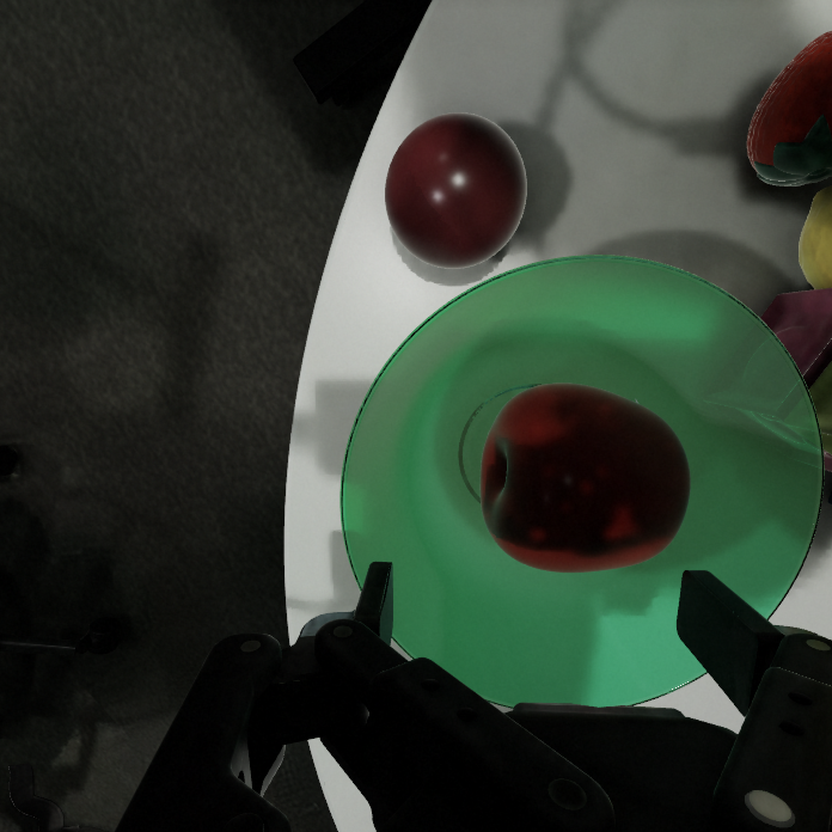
Question: For my depth test, please say which of the small red fruit at column 796, row 146 and the swivel chair at column 97, row 642 is the farther object.
Answer: The swivel chair, it's more distant.

Question: Edge to edge, how wide is the dark red fruit at column 462, row 159?
Answer: The dark red fruit at column 462, row 159: about 5.1 cm.

Question: What gripper opening do I need for the red apple?
Answer: Approximately 7.7 cm.

Question: What distance separates the dark red fruit at column 462, row 159 from the camera?
Answer: Around 17.0 cm.

